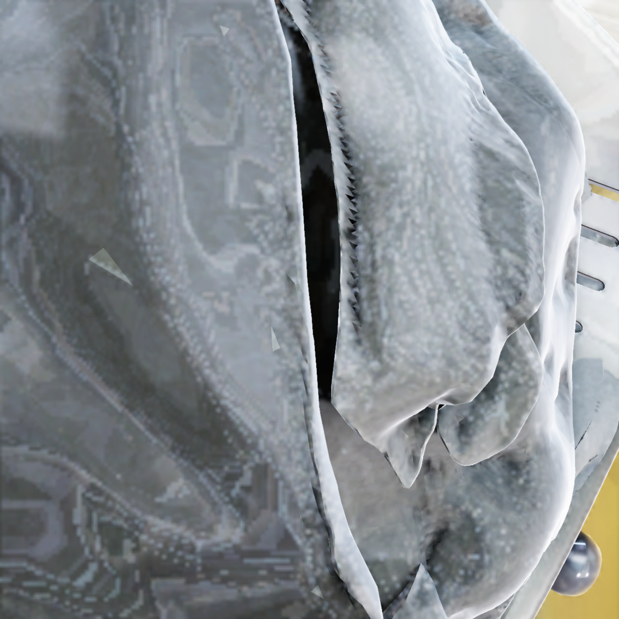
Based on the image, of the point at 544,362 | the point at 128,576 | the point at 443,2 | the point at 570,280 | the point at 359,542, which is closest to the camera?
the point at 128,576

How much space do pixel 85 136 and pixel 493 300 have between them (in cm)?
10.7

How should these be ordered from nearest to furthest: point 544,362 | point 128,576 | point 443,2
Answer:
point 128,576 → point 544,362 → point 443,2

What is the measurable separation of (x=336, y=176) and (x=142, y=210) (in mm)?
51

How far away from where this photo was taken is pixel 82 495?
6.13 inches

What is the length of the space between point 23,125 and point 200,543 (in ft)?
0.38

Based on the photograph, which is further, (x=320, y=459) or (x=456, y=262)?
(x=456, y=262)

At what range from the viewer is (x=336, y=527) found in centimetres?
14.7

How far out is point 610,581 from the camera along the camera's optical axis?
59.3 centimetres

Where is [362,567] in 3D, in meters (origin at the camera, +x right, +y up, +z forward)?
(0.012, -0.056, 0.158)

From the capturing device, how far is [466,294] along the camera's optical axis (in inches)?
6.70

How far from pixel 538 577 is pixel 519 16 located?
27.3 centimetres

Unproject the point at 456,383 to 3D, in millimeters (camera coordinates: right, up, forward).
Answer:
(33, -16, 162)

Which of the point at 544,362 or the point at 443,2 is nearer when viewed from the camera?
the point at 544,362

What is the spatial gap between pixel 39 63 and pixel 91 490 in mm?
111

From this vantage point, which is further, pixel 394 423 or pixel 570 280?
pixel 570 280

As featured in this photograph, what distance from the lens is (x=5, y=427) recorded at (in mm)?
164

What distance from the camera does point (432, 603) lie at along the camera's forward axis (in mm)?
224

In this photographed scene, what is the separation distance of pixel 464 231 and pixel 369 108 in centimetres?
4.1

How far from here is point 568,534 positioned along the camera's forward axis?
31.5cm

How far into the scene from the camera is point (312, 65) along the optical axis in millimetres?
266

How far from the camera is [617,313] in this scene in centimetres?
34.9

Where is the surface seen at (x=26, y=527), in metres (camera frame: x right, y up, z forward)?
(-0.061, -0.047, 0.156)
